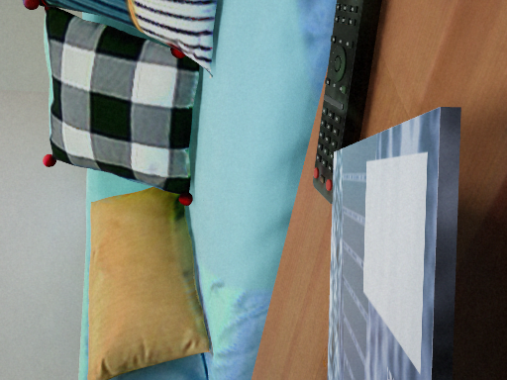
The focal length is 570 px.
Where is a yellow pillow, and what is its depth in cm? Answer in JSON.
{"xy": [161, 323], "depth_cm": 112.6}
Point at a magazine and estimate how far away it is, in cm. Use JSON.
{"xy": [385, 297], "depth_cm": 15.5}
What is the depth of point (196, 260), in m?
1.271
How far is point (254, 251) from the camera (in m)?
0.882
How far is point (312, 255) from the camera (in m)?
0.488
